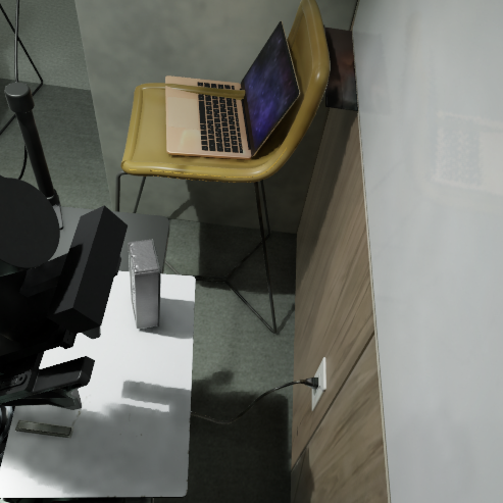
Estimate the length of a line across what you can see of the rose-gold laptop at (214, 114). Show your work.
True size: about 34.3 cm
Endpoints: (166, 138), (295, 75)
Size in the image = sqrt((295 - 166)^2 + (138 - 75)^2) = 144 px
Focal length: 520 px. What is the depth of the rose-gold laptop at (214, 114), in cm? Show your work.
Depth = focal length * true size / size in the image = 520 * 34.3 / 144 = 123.9 cm
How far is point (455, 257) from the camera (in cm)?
58.0
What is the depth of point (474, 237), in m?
0.539
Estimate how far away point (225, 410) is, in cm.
166.7
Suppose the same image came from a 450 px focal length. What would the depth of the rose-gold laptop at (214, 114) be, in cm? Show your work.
Depth = focal length * true size / size in the image = 450 * 34.3 / 144 = 107.2 cm
